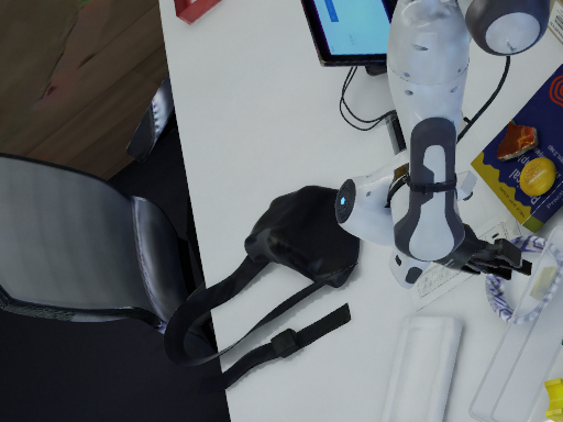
Estimate the camera's range to the white rectangular slab at <421, 386>.
(A) 2.44 m (B) 1.44 m (C) 4.14 m (D) 0.85 m
(A) 2.44 m
Estimate the camera's range to the reddish-brown toy food at <520, 139>.
(A) 1.20 m (B) 5.02 m (C) 2.45 m
(C) 2.45 m
Estimate the camera's range to the toy bun at <536, 171>.
(A) 2.39 m (B) 10.65 m (C) 22.48 m (D) 5.05 m
(A) 2.39 m
Estimate the camera's range to the black fabric bag at <311, 228>.
(A) 5.48 m (B) 2.73 m (C) 10.98 m
(B) 2.73 m
Estimate the camera's range to pixel <431, 177>.
(A) 0.94 m (B) 1.97 m (C) 0.44 m (D) 0.21 m
(B) 1.97 m
Estimate the camera's range to pixel <439, 357>.
(A) 2.44 m (B) 4.02 m (C) 6.62 m (D) 10.90 m
(A) 2.44 m
I need to know: is pixel <466, 87> over 4 m from the camera?
(A) No (B) Yes
(A) No
At what distance from the camera does pixel <496, 241> appear?
(A) 1.05 m (B) 2.24 m (C) 4.75 m
(B) 2.24 m
